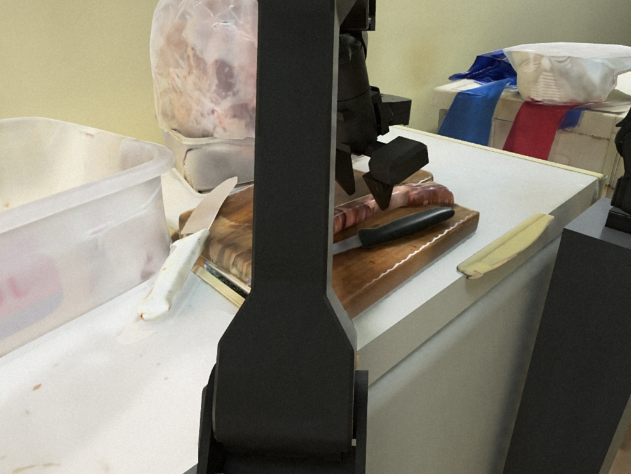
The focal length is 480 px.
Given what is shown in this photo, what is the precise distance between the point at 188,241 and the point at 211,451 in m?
0.366

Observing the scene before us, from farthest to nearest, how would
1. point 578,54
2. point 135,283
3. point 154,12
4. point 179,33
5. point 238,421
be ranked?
point 578,54
point 154,12
point 179,33
point 135,283
point 238,421

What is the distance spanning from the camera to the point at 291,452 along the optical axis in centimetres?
23.8

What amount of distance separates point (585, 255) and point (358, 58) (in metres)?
0.414

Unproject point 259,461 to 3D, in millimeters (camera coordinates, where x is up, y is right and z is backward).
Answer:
(-124, -31, -267)

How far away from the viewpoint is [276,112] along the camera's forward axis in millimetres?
240

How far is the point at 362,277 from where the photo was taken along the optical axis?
0.520 metres

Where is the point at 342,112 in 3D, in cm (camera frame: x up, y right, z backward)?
(13.9, 3.1, -53.6)

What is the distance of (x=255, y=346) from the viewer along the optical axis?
0.237 metres

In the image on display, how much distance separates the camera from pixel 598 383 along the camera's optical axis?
0.711 meters

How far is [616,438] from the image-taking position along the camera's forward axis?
2.526 feet

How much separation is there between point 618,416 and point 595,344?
117 mm

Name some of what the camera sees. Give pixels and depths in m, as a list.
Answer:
- red cloth [532, 133]: 1.090 m
- white handled large knife [179, 275]: 0.524 m
- black handled knife [429, 217]: 0.596 m

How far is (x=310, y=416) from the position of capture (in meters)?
0.229

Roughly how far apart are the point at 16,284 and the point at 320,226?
35.4 cm

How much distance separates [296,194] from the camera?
0.785 feet

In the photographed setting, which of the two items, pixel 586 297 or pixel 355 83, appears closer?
pixel 355 83

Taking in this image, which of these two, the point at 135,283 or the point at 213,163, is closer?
the point at 135,283
